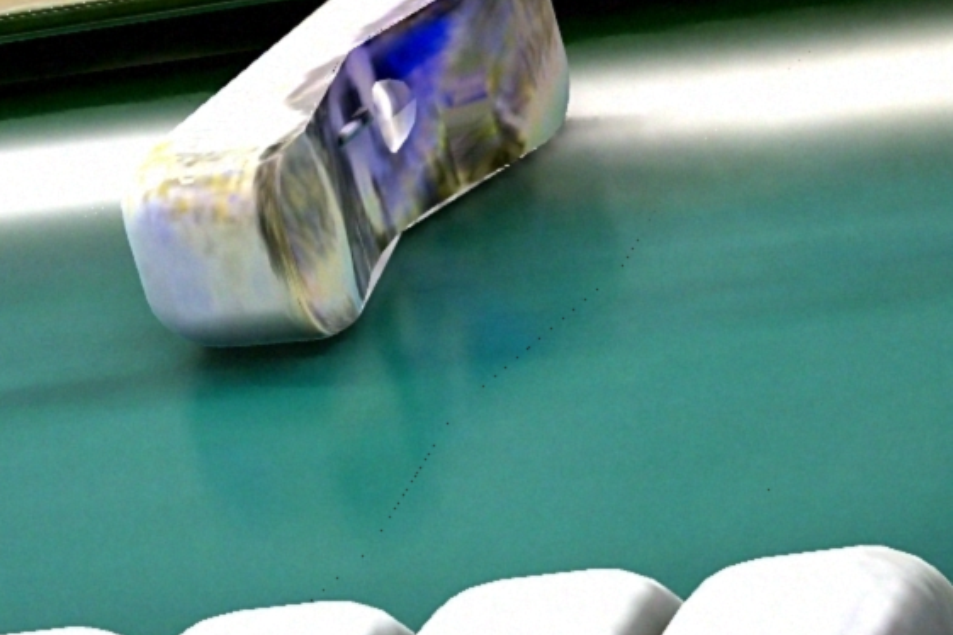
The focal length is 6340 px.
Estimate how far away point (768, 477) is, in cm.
76.5
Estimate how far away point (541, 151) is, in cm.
91.0
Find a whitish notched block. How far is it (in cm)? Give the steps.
Pixel: (354, 167)
Edges: (270, 48), (416, 222)
Size in pixels = sqrt((416 - 270)**2 + (222 - 48)**2) = 227 px
True size ~ 3.2 cm
Distance = focal length * true size / size in pixels = 6340 * 3.2 / 227 = 89.4 cm
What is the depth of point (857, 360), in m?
0.794
